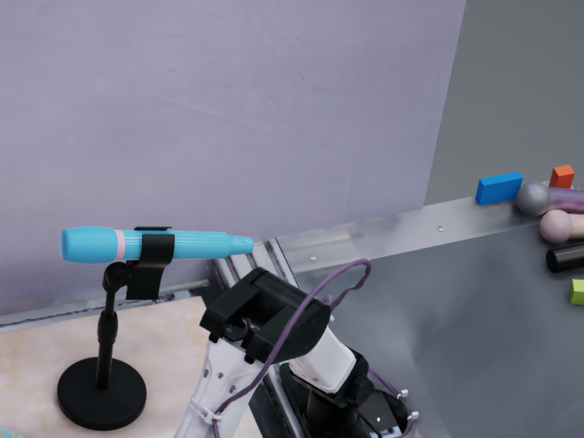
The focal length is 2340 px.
The range from the camera to the black stand seen at (101, 387) is 2.88 meters.
Judging by eye, the black cylindrical rod seen at (580, 253) is 3.13 meters from the camera.
From the lens, the purple rod seen at (537, 199) is about 3.18 meters away.
Taking depth into account, the black cylindrical rod seen at (580, 253) and the point at (299, 245) are 0.38 meters apart.
The blue block seen at (498, 192) lies at roughly 3.21 meters from the camera.
The depth of the point at (427, 425) is 2.93 meters.
